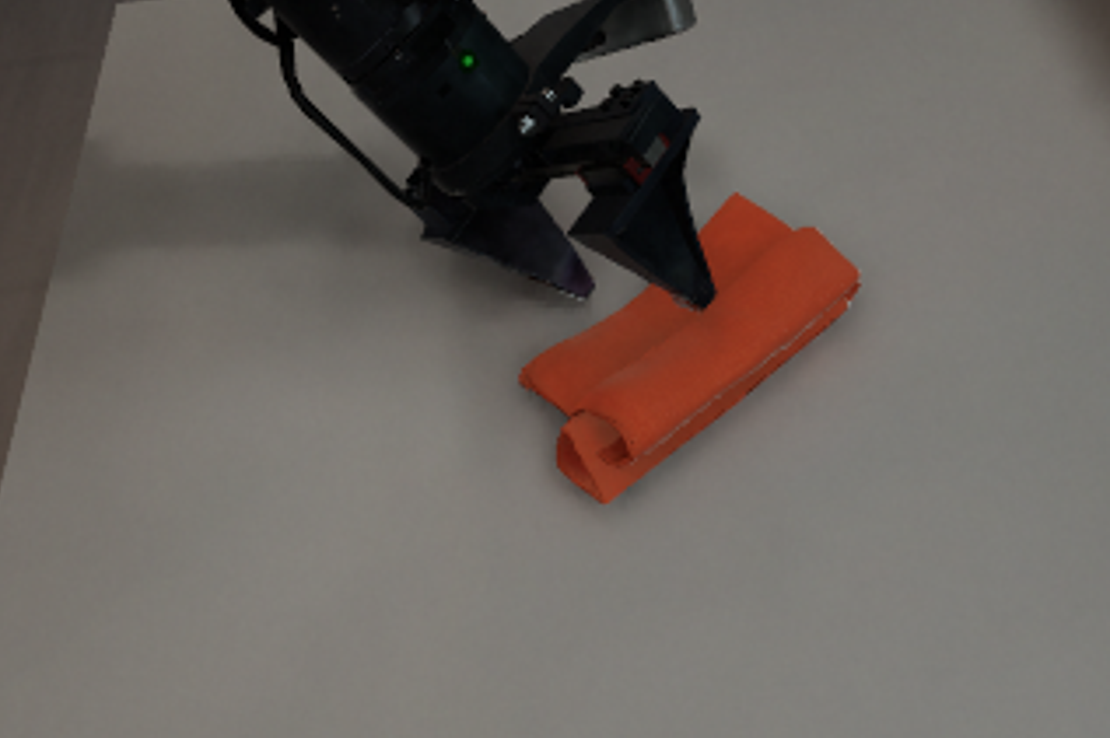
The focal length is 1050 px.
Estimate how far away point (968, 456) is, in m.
0.457
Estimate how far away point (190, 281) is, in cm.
55.4
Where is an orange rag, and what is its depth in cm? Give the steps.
Location: (761, 323)
Edges: (556, 445), (818, 229)
Span in pixels = √((818 - 556)² + (445 - 229)²) = 340 px
Physical span ≈ 16.2 cm
Distance = focal length × physical span / span in pixels = 1050 × 16.2 / 340 = 50.0 cm
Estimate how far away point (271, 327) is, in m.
0.531
